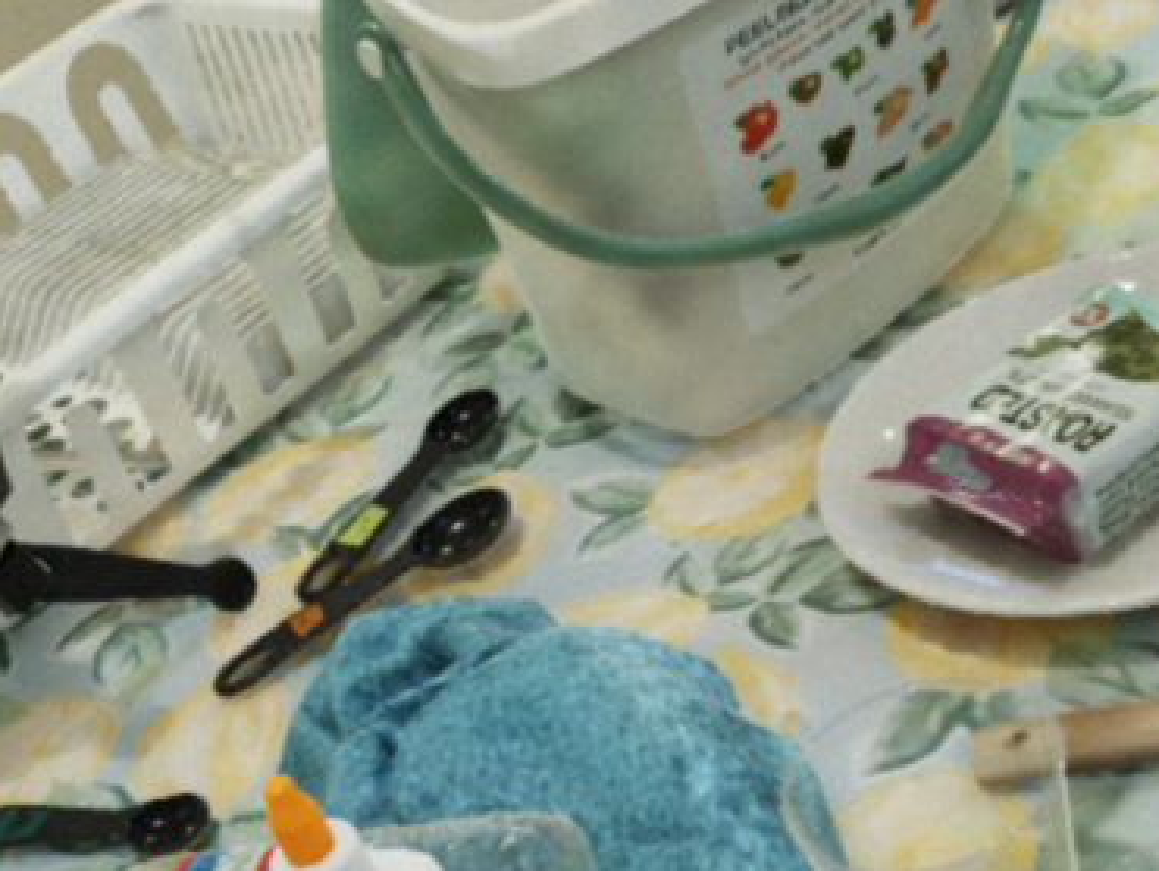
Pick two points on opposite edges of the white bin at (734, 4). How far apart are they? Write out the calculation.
Actual span ≈ 29.6 cm
Edges: (323, 100), (1036, 21)
Span in pixels = √((1036 − 323)² + (100 − 21)²) = 717 px
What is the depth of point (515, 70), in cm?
84.9
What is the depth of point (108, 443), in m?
1.063
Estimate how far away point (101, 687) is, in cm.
99.8
